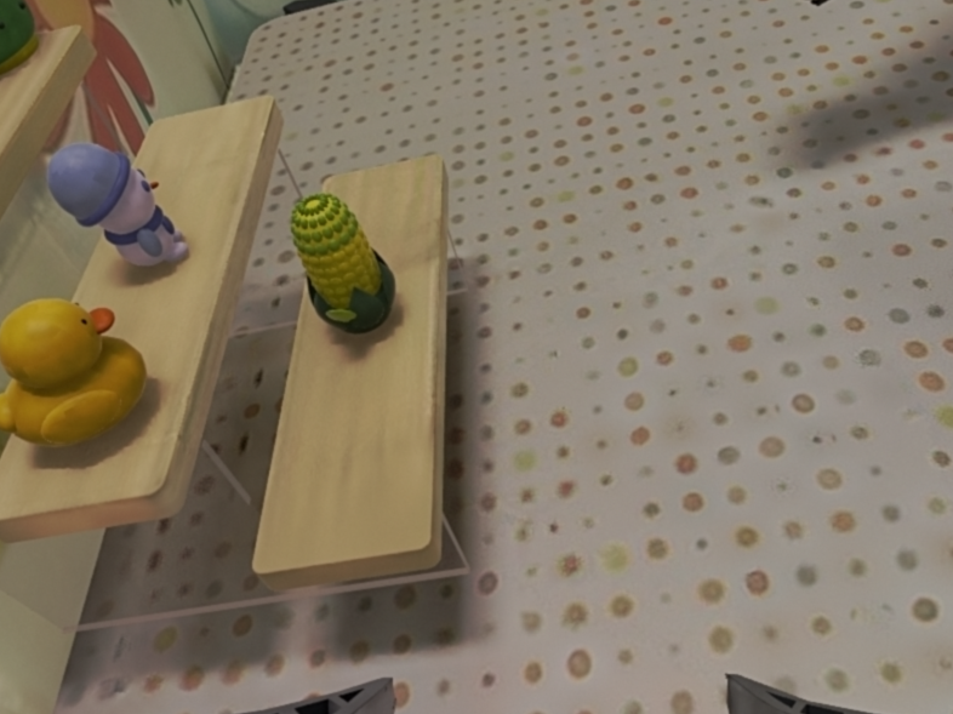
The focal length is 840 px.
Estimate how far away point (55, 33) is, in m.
0.318
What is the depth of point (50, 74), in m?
0.294
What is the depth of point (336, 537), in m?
0.244
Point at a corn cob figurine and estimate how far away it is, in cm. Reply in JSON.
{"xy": [360, 293], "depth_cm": 27.9}
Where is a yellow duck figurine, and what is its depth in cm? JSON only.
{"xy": [90, 376], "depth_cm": 21.6}
